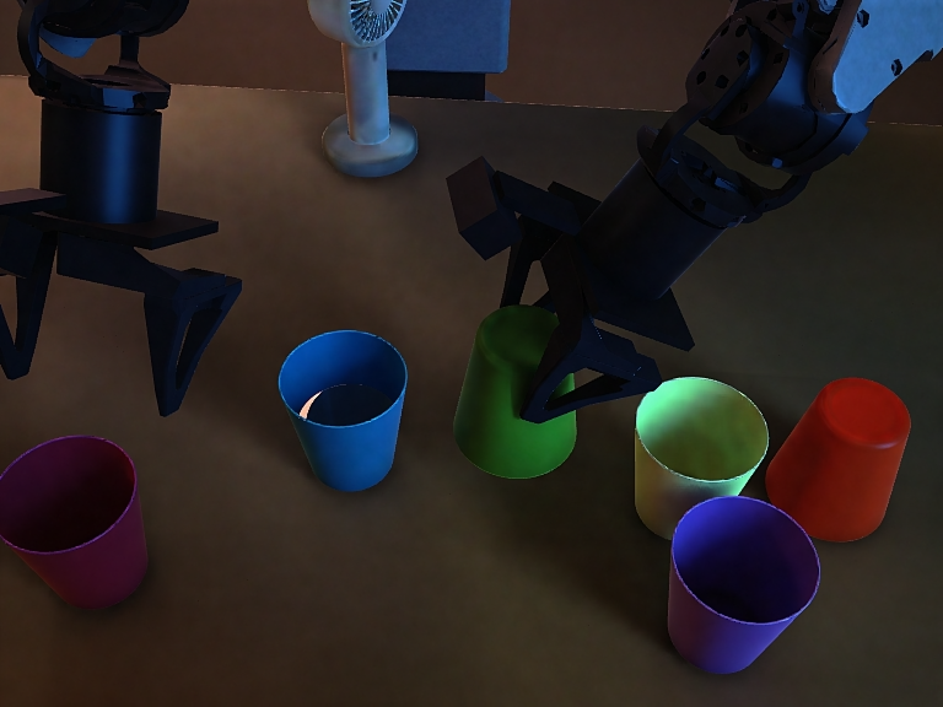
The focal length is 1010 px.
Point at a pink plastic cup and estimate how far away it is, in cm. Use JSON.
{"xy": [62, 523], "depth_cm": 61.5}
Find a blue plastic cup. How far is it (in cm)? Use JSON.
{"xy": [351, 387], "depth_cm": 66.8}
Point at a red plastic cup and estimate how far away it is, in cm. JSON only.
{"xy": [861, 432], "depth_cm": 59.4}
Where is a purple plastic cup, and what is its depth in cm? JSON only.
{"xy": [716, 629], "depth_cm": 52.8}
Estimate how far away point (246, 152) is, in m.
0.901
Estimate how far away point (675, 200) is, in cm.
49.5
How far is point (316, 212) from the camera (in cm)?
84.8
